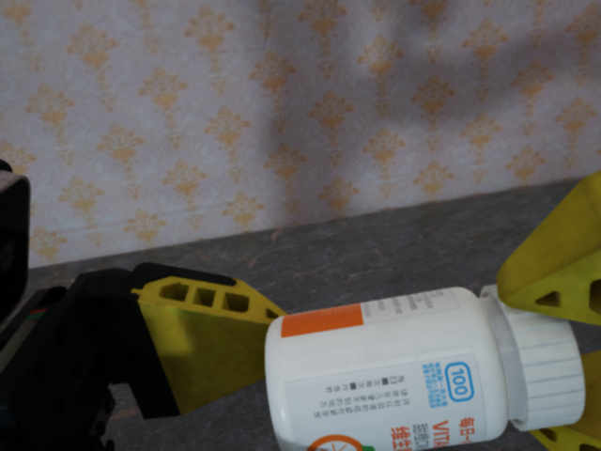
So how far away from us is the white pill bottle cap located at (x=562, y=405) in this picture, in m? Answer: 0.134m
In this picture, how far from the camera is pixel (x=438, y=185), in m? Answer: 0.781m
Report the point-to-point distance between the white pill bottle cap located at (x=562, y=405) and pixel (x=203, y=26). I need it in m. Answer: 0.611m
